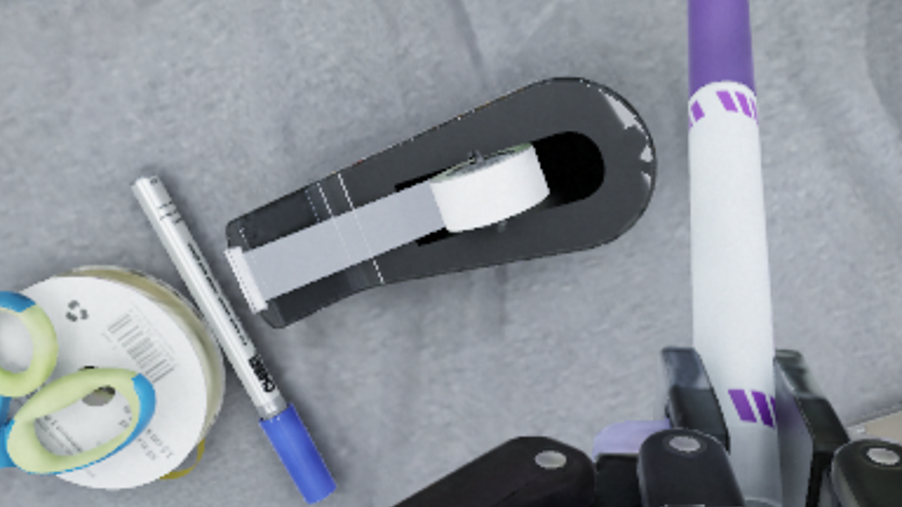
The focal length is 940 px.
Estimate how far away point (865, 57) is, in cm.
38.2
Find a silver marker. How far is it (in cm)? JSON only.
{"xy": [167, 221], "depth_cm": 39.6}
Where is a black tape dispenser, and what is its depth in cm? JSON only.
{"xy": [583, 156], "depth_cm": 37.9}
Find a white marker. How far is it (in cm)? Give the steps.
Location: (736, 273)
Endpoints: (693, 313), (772, 309)
Apparent span = √((772 − 693)² + (313 − 309)²) = 79 px
True span ≈ 1.4 cm
Distance from the camera = focal length × true span / apparent span = 940 × 1.4 / 79 = 16.7 cm
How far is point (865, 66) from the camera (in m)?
0.383
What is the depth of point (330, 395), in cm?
43.1
